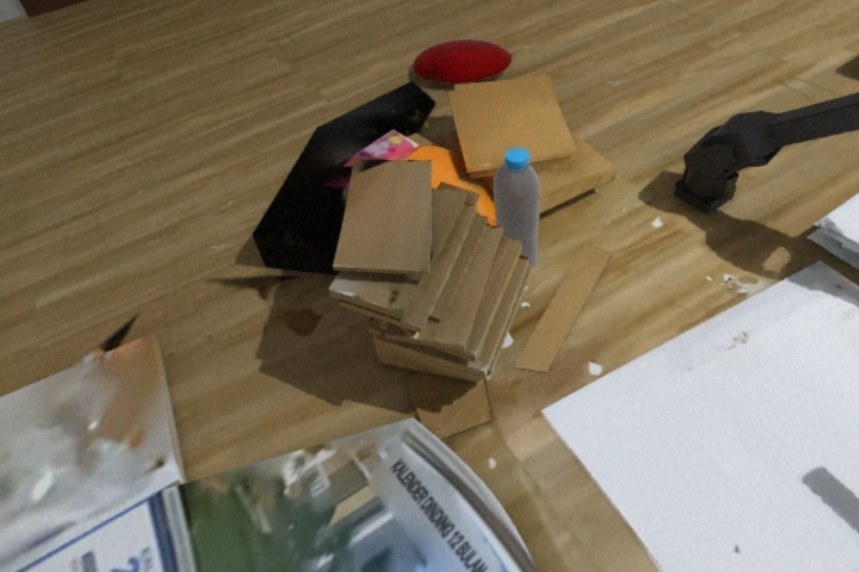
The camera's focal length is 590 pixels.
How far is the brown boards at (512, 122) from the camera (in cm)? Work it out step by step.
Real size: about 18.1 cm
Edge pixels: (456, 132), (561, 114)
Size in the image = sqrt((561 - 456)^2 + (132 - 114)^2) = 107 px
Depth = focal length * real size / size in the image = 590 * 18.1 / 107 = 99.8 cm
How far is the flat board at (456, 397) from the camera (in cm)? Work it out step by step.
Real size: about 10.1 cm
Edge pixels: (416, 412), (487, 386)
Size in the image = sqrt((487 - 416)^2 + (412 - 386)^2) = 76 px
Depth = focal length * real size / size in the image = 590 * 10.1 / 76 = 78.4 cm
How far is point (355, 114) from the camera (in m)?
1.23
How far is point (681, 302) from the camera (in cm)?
83.2
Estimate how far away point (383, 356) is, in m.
0.82
